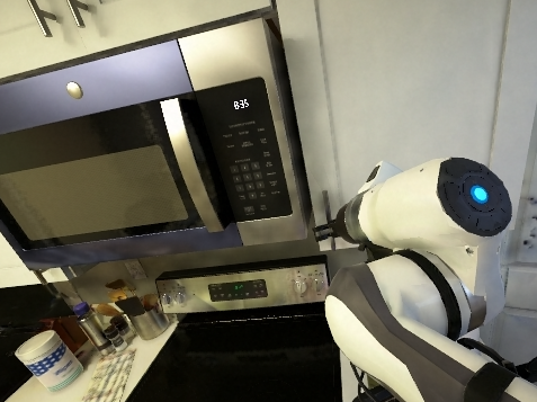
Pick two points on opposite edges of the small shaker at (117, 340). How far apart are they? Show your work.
Actual size ≈ 13.2 cm
Opposite edges: (107, 326), (124, 350)
Apparent size = √((124 − 107)² + (350 − 326)²) = 29 px
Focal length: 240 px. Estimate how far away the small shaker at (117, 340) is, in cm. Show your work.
Distance from the camera = focal length × actual size ÷ apparent size = 240 × 13.2 ÷ 29 = 109.2 cm
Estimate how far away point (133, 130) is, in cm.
45.3
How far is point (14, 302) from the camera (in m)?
1.024
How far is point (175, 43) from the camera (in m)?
0.390
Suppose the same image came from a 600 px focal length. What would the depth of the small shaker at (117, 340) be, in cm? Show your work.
Distance from the camera = focal length × actual size ÷ apparent size = 600 × 13.2 ÷ 29 = 273.1 cm
